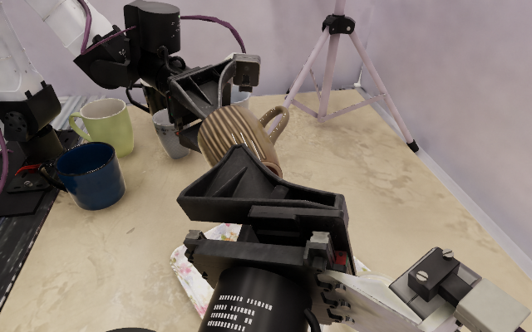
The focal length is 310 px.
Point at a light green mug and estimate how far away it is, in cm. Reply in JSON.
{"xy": [96, 119], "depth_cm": 56.0}
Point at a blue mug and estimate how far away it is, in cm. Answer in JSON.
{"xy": [103, 173], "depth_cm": 48.5}
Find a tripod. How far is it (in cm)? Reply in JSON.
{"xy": [347, 26], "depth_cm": 58.8}
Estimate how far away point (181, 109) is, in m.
0.41
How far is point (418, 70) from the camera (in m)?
0.68
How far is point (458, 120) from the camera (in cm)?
58.4
